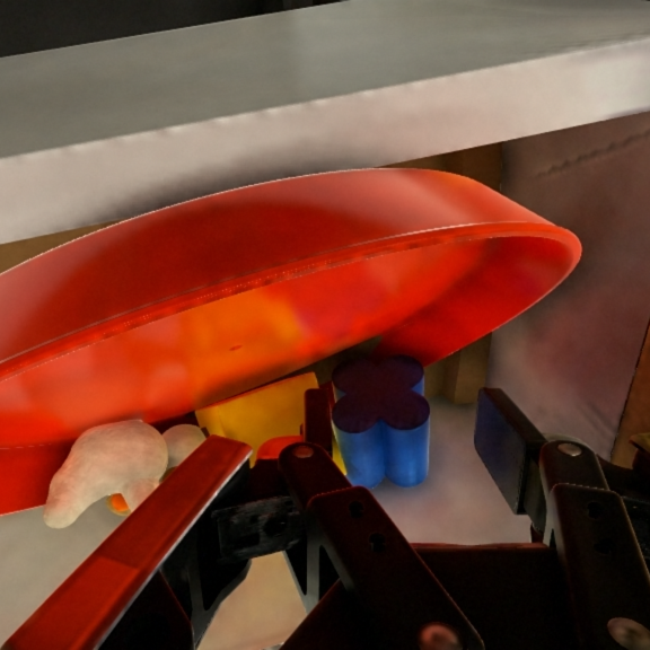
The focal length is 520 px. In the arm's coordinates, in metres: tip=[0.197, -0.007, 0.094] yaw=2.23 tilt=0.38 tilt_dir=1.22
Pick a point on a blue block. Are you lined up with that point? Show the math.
Blue block: pixel (398, 439)
Where the gripper would land: (362, 336)
Error right in the picture ~ 0.004 m
Error up in the picture ~ -0.022 m
Picture right, in the arm's axes = (cos(yaw), sin(yaw)) = (cos(2.23), sin(2.23)) = (-0.612, 0.790)
Picture up, in the arm's axes = (-sin(yaw), cos(yaw)) = (-0.790, -0.612)
Move = error right * picture right + error up * picture up = 0.004 * (-0.612, 0.790) + (-0.022) * (-0.790, -0.612) = (0.015, 0.017) m
Goal = tip + move = (0.197, -0.007) + (0.015, 0.017) = (0.212, 0.010) m
Distance to move = sqrt(0.015**2 + 0.017**2) = 0.023 m
Lined up (within 0.02 m)? 0.023 >= 0.02, so no
